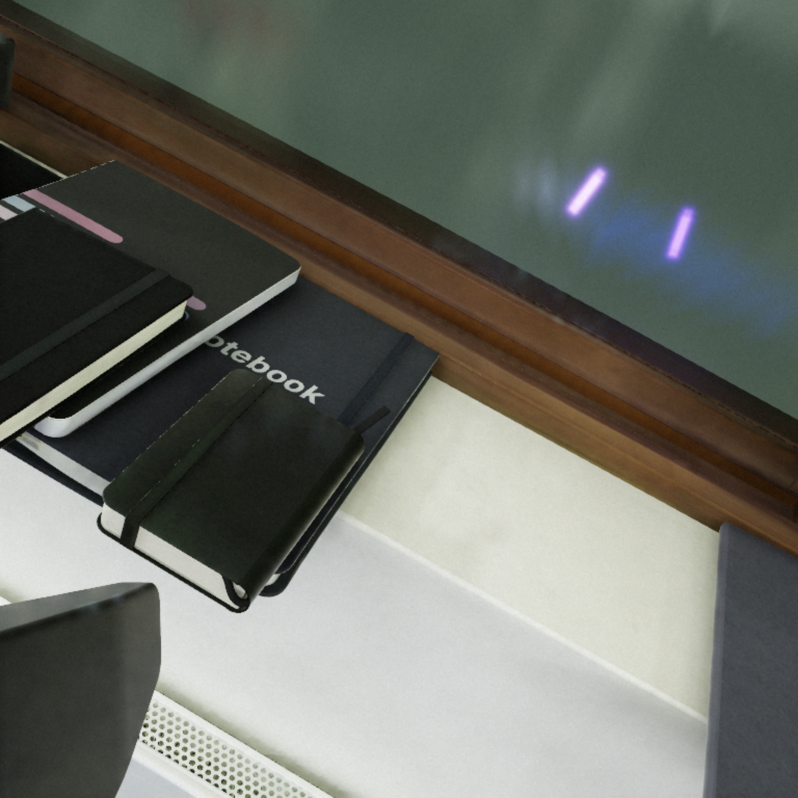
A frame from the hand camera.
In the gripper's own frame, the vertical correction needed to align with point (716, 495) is 7 cm down.
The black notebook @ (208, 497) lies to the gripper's left.
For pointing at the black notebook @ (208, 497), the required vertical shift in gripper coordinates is down.
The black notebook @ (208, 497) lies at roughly 35 cm from the camera.
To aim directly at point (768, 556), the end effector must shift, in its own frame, down.
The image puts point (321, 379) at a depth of 46 cm.
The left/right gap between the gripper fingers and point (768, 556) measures 19 cm to the right.
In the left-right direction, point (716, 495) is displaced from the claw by 17 cm to the right.
